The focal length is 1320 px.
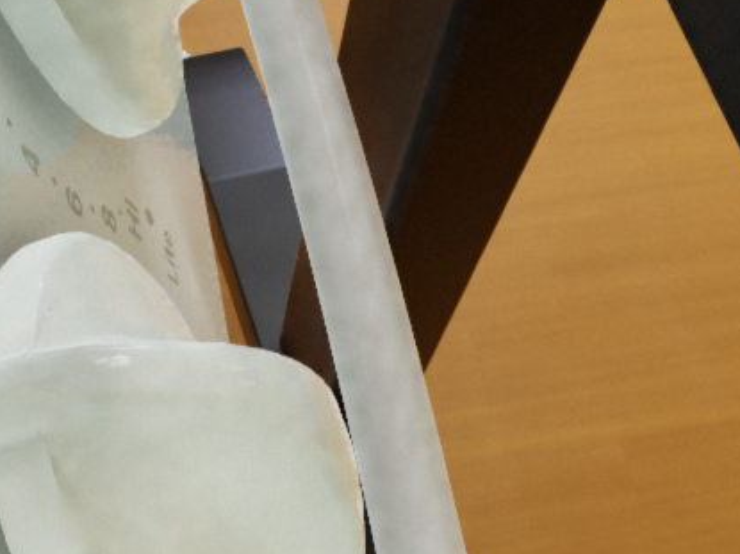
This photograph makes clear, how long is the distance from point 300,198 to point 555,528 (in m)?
0.823

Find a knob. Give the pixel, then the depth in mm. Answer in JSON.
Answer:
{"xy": [138, 551], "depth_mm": 115}

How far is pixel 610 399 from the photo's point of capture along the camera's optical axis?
1.105m

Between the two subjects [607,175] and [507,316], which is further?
[607,175]

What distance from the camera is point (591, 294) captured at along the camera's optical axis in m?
1.147

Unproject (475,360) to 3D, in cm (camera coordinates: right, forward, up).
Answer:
(8.7, 110.2, -7.0)

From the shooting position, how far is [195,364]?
0.366 ft

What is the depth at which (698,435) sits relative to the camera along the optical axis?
43.44 inches

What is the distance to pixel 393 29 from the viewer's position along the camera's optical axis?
1.735ft

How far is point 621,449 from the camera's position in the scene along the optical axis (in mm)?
1087

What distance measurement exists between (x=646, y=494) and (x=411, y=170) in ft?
1.960

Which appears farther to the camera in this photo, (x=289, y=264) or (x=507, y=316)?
(x=507, y=316)

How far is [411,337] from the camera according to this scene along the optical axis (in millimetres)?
262

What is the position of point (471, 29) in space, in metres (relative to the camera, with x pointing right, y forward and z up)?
(0.036, 0.474, 0.087)

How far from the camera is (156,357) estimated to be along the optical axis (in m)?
0.110

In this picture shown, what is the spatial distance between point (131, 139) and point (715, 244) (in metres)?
1.061

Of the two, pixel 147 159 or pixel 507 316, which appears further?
pixel 507 316

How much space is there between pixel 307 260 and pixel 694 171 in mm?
568
